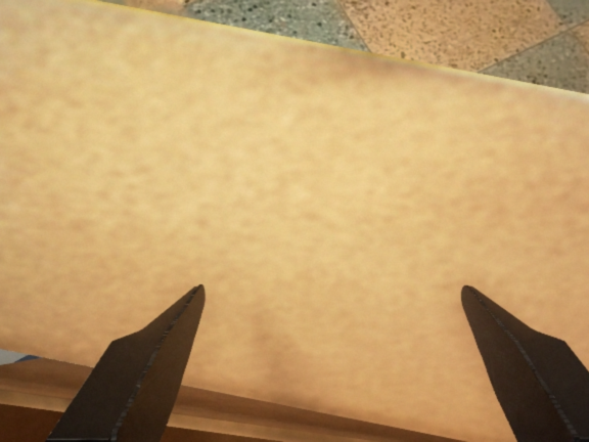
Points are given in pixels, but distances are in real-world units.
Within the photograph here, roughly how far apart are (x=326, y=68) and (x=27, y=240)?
0.461 ft

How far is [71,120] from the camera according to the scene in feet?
0.488

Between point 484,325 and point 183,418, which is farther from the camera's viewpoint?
point 183,418

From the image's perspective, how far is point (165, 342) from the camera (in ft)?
0.326

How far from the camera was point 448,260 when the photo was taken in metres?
0.146

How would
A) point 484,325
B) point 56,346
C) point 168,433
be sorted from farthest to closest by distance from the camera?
point 168,433, point 56,346, point 484,325

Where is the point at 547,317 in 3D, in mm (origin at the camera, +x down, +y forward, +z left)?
(38, 147, -101)

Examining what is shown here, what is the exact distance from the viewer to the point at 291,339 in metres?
0.166

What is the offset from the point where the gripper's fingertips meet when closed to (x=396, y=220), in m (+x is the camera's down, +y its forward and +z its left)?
(-0.021, 0.008, -0.025)

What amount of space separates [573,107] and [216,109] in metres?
0.122

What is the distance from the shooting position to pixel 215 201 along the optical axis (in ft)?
0.495

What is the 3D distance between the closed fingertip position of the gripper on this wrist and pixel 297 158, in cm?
4.6

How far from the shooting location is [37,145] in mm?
154

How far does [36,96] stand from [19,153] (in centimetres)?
2.4

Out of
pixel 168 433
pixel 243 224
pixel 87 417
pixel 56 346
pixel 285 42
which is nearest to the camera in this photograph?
pixel 87 417

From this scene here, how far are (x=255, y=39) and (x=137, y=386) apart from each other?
0.356 feet

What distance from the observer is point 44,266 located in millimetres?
171

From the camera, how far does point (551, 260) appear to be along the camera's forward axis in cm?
14.0

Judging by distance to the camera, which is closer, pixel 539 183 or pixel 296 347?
pixel 539 183

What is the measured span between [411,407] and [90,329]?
0.147 m

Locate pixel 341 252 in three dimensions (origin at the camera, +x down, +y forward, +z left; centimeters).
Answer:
(1.2, 15.1, -1.8)

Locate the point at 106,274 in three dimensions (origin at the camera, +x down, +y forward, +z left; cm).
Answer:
(2.3, 16.8, 7.8)

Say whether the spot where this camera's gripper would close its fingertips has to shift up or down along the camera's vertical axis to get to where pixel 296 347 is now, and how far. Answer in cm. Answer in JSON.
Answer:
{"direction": "down", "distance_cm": 3.3}

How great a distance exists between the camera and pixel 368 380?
168 millimetres

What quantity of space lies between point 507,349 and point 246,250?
0.097 meters

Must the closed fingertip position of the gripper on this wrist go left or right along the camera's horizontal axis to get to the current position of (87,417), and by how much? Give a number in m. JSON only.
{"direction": "left", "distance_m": 0.055}

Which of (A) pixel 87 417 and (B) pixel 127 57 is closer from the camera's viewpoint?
(A) pixel 87 417
